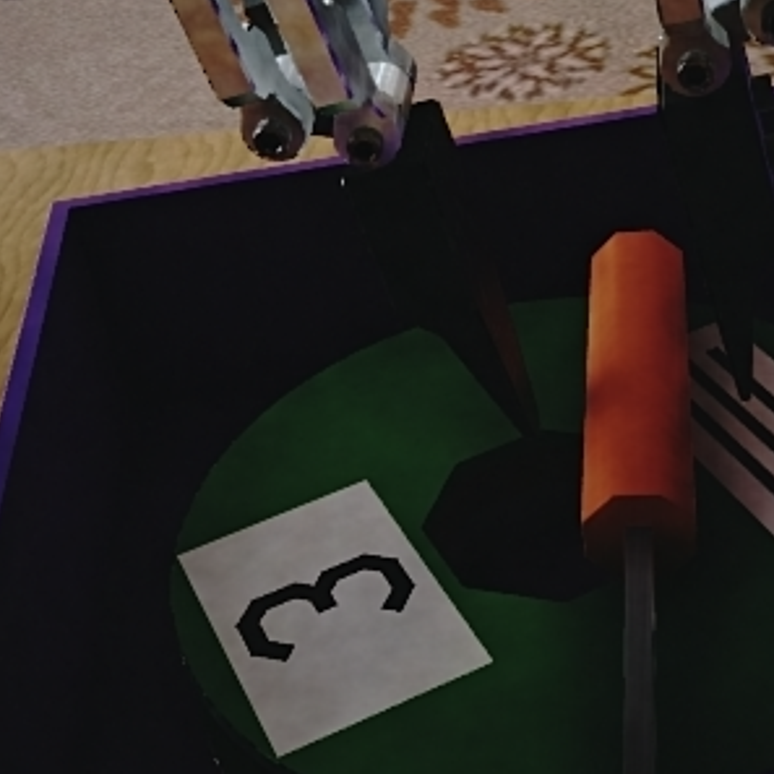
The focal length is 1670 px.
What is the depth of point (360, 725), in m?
0.238
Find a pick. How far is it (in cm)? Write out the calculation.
Location: (629, 379)
Opposite edges: (581, 518), (695, 508)
Size in the image = sqrt((695 - 581)**2 + (518 - 508)**2) = 114 px
True size ~ 1.7 cm
Distance from the camera = focal length * true size / size in the image = 1670 * 1.7 / 114 = 24.9 cm
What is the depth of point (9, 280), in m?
0.415
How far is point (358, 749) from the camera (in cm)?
23.4
